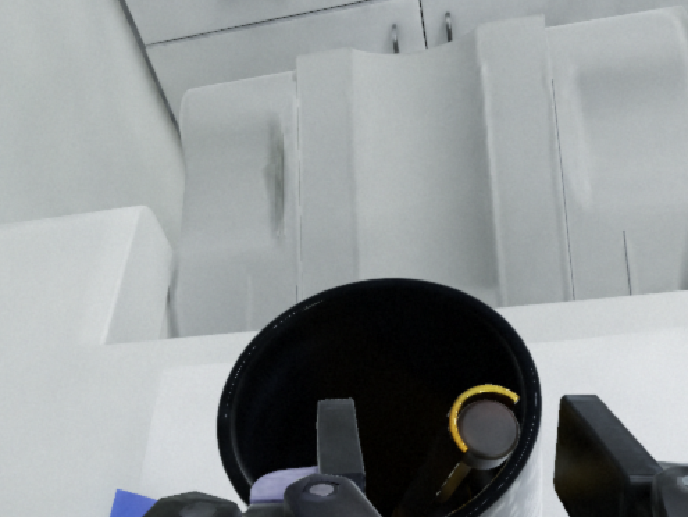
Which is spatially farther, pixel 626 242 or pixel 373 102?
pixel 373 102

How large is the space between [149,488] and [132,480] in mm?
12

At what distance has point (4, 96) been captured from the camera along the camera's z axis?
1.01 m

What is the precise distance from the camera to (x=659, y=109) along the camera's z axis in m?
0.57

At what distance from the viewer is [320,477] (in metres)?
0.13

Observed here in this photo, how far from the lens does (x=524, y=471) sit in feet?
0.68

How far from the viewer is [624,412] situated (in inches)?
15.18

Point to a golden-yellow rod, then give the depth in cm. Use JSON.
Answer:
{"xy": [456, 446], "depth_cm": 17.7}

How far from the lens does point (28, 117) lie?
1056 millimetres

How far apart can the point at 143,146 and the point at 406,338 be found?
3.974 feet

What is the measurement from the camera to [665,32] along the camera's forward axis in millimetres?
574

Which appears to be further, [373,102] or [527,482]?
[373,102]

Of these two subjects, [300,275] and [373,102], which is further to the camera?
[373,102]

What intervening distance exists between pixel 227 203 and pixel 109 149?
726 millimetres

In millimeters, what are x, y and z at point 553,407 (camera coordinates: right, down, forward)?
(96, 70, 394)

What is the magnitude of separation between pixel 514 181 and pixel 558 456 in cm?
40.0

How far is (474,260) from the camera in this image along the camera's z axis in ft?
1.82

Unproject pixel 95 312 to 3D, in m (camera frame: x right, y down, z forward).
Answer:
(-0.150, 0.032, 0.498)
